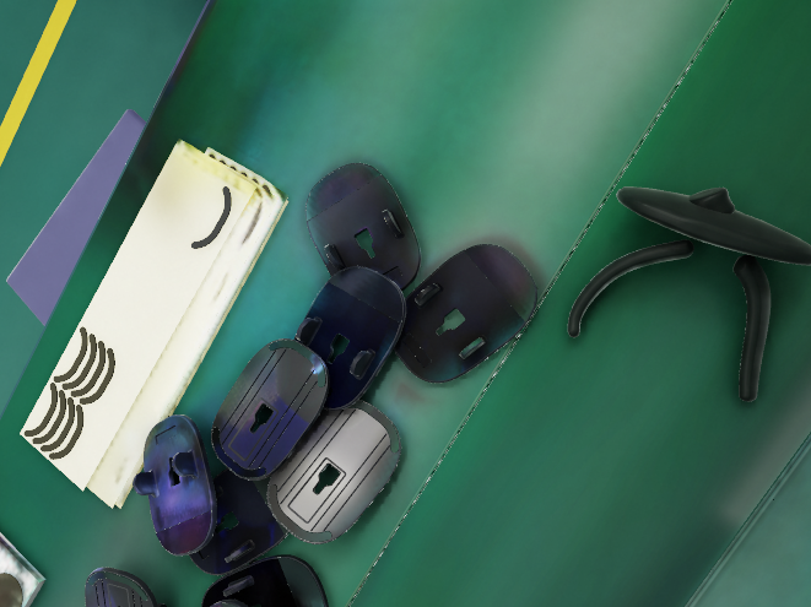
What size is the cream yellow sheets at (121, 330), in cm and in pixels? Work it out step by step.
Real span ≈ 35.5 cm
Edges: (48, 459), (217, 163)
Apparent span = √((217 − 48)² + (459 − 163)²) = 341 px
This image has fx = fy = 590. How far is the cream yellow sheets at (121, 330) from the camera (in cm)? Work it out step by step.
Depth = focal length × real span / apparent span = 590 × 35.5 / 341 = 61.4 cm
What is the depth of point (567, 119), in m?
0.48
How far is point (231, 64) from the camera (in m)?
0.58
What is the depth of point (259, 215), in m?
0.56
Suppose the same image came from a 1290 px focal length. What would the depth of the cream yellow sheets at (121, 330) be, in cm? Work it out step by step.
Depth = focal length × real span / apparent span = 1290 × 35.5 / 341 = 134.3 cm
